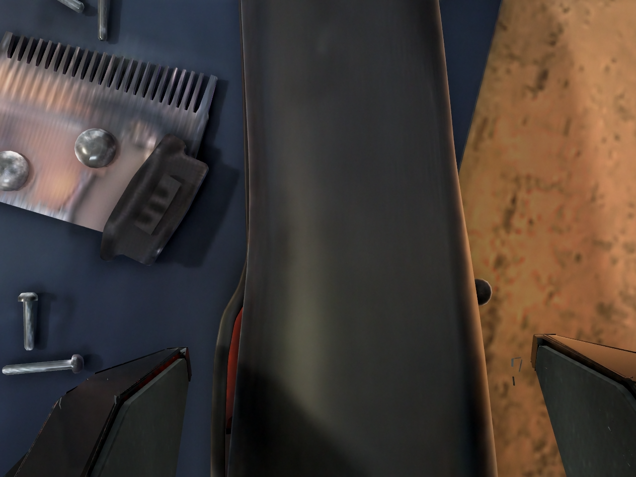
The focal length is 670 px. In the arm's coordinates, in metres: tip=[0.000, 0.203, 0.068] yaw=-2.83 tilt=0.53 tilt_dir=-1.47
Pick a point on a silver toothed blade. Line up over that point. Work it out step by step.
Silver toothed blade: pixel (28, 92)
Going straight down, the gripper lands at: (346, 346)
Error right in the picture: about -0.062 m
Error up in the picture: about 0.055 m
Picture right, in the arm's axes = (cos(yaw), sin(yaw)) = (cos(-2.83), sin(-2.83)) = (-0.952, -0.307)
Picture up, in the arm's axes = (-sin(yaw), cos(yaw)) = (0.307, -0.952)
Move = error right * picture right + error up * picture up = -0.062 * (-0.952, -0.307) + 0.055 * (0.307, -0.952) = (0.076, -0.033) m
Goal = tip + move = (0.000, 0.203) + (0.076, -0.033) = (0.076, 0.170) m
Length of the move = sqrt(0.076^2 + (-0.033)^2) = 0.083 m
Lined up to begin with (within 0.02 m)? 0.083 >= 0.02, so no
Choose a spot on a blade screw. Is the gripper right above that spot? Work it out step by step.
Blade screw: pixel (89, 146)
Going straight down, the gripper lands at: (346, 346)
Error right in the picture: about -0.049 m
Error up in the picture: about 0.042 m
Picture right, in the arm's axes = (cos(yaw), sin(yaw)) = (cos(-2.83), sin(-2.83)) = (-0.952, -0.307)
Picture up, in the arm's axes = (-sin(yaw), cos(yaw)) = (0.307, -0.952)
Move = error right * picture right + error up * picture up = -0.049 * (-0.952, -0.307) + 0.042 * (0.307, -0.952) = (0.060, -0.025) m
Goal = tip + move = (0.000, 0.203) + (0.060, -0.025) = (0.060, 0.178) m
Length of the move = sqrt(0.060^2 + (-0.025)^2) = 0.065 m
Lined up (within 0.02 m)? 0.065 >= 0.02, so no
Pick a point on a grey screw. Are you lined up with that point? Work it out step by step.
Grey screw: pixel (101, 33)
Going straight down, the gripper lands at: (346, 346)
Error right in the picture: about -0.047 m
Error up in the picture: about 0.068 m
Picture right, in the arm's axes = (cos(yaw), sin(yaw)) = (cos(-2.83), sin(-2.83)) = (-0.952, -0.307)
Picture up, in the arm's axes = (-sin(yaw), cos(yaw)) = (0.307, -0.952)
Move = error right * picture right + error up * picture up = -0.047 * (-0.952, -0.307) + 0.068 * (0.307, -0.952) = (0.066, -0.050) m
Goal = tip + move = (0.000, 0.203) + (0.066, -0.050) = (0.066, 0.153) m
Length of the move = sqrt(0.066^2 + (-0.050)^2) = 0.083 m
Lined up (within 0.02 m)? 0.083 >= 0.02, so no
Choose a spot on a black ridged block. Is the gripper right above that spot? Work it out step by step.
Black ridged block: pixel (165, 176)
Going straight down, the gripper lands at: (346, 346)
Error right in the picture: about -0.033 m
Error up in the picture: about 0.035 m
Picture right, in the arm's axes = (cos(yaw), sin(yaw)) = (cos(-2.83), sin(-2.83)) = (-0.952, -0.307)
Picture up, in the arm's axes = (-sin(yaw), cos(yaw)) = (0.307, -0.952)
Move = error right * picture right + error up * picture up = -0.033 * (-0.952, -0.307) + 0.035 * (0.307, -0.952) = (0.042, -0.023) m
Goal = tip + move = (0.000, 0.203) + (0.042, -0.023) = (0.042, 0.180) m
Length of the move = sqrt(0.042^2 + (-0.023)^2) = 0.048 m
Lined up (within 0.02 m)? 0.048 >= 0.02, so no
